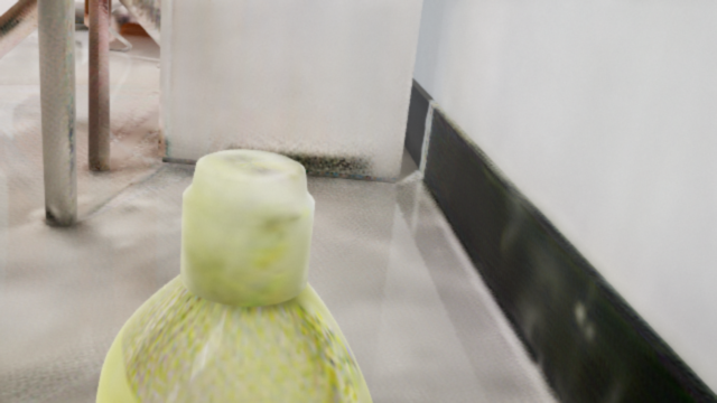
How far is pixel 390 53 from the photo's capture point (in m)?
0.794

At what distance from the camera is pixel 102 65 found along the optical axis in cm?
82.2

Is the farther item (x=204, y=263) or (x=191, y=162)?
(x=191, y=162)

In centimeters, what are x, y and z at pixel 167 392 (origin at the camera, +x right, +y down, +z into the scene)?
(-4.3, 4.3, 16.9)

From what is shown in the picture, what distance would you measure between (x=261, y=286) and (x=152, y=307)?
0.110 feet

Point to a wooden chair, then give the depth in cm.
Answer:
(59, 175), 62.1 cm

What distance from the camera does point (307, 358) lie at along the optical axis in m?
0.177

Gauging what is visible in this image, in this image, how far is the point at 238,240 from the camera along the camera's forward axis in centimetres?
17.0

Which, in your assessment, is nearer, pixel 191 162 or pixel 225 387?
pixel 225 387

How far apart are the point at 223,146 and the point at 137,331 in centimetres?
64.8

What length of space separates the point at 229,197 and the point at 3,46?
0.942m

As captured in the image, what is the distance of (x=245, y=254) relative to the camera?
171mm

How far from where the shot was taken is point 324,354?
0.181 m

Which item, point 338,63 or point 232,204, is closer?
point 232,204

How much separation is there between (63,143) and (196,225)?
1.604 feet

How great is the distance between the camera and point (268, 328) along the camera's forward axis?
0.578ft

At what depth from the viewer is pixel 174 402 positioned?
16.7 centimetres

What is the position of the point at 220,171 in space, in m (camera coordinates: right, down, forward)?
(-0.032, -0.007, 0.171)
